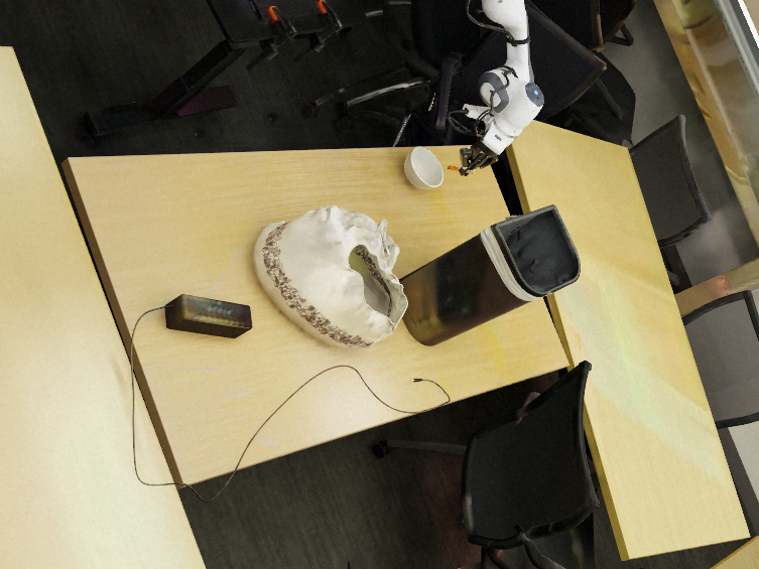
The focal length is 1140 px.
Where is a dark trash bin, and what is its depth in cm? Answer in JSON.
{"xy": [432, 308], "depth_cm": 300.6}
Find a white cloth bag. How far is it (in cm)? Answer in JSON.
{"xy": [305, 276], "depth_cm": 268.5}
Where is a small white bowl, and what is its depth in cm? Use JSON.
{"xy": [418, 165], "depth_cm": 335.8}
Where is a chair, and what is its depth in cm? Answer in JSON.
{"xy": [542, 531], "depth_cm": 316.8}
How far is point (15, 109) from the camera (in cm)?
243.8
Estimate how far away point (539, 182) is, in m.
3.822
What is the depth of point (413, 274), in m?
3.016
